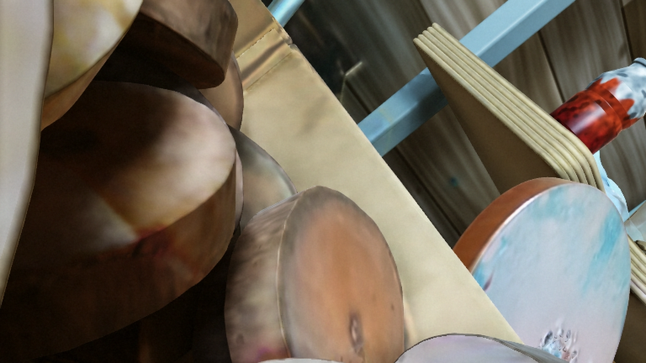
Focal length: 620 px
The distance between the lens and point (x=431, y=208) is 29.5 inches.
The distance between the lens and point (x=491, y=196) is 30.8 inches.
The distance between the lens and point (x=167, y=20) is 5.2 inches.
